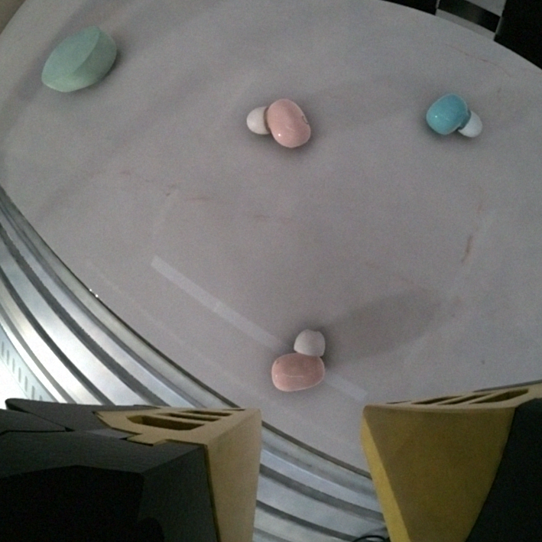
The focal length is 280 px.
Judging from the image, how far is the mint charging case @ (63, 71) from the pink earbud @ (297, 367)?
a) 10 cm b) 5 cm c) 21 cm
c) 21 cm
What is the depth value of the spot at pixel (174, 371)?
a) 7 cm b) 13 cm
b) 13 cm
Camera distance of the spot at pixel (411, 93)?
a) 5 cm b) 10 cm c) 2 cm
b) 10 cm
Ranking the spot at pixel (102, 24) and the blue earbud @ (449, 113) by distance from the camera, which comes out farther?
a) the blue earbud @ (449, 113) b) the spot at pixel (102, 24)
b) the spot at pixel (102, 24)
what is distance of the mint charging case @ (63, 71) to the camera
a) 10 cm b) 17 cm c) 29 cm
a) 10 cm
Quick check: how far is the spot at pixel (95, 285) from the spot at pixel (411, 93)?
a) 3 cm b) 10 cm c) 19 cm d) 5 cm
c) 19 cm
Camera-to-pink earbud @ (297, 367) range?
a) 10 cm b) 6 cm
a) 10 cm
